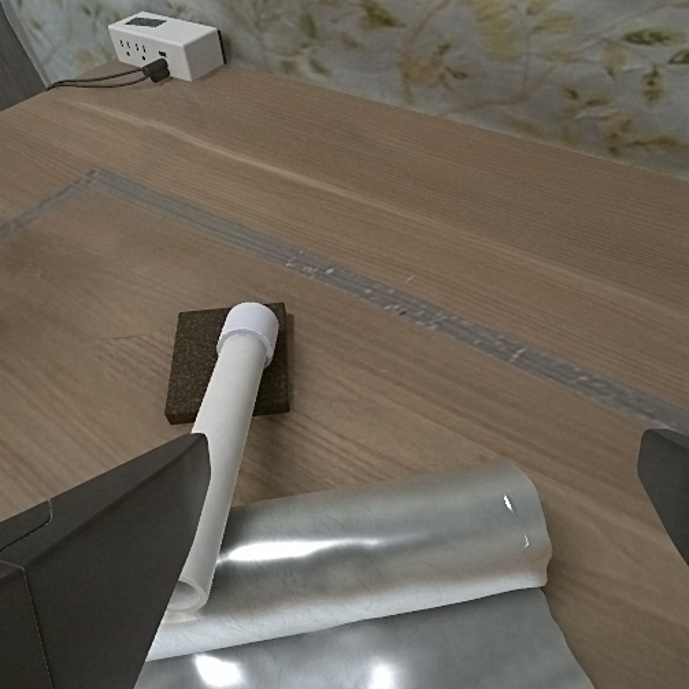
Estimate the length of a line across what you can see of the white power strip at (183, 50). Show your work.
Actual size: about 15.1 cm
Opposite edges: (109, 33), (225, 60)
Size in the image = sqrt((225 - 109)^2 + (60 - 33)^2) = 119 px
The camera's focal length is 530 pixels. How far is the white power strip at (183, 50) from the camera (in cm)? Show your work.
Distance = focal length * actual size / size in the image = 530 * 15.1 / 119 = 67.3 cm
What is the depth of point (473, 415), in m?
0.323
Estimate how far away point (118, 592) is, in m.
0.075
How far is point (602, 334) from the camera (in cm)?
36.1
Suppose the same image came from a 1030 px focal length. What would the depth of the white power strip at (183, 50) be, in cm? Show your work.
Distance = focal length * actual size / size in the image = 1030 * 15.1 / 119 = 130.7 cm
